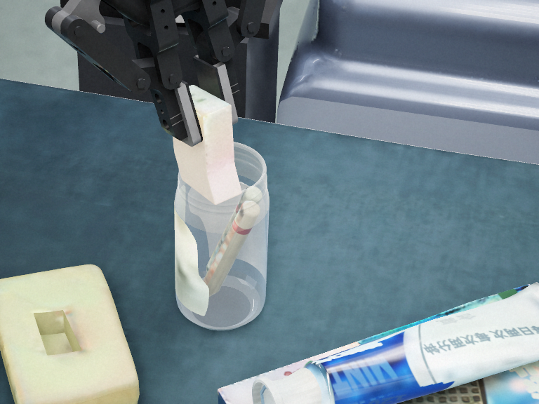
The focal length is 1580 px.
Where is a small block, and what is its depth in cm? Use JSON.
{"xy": [216, 165], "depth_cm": 85.2}
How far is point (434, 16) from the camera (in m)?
1.25
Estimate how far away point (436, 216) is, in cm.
108.4
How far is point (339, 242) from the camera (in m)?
1.06
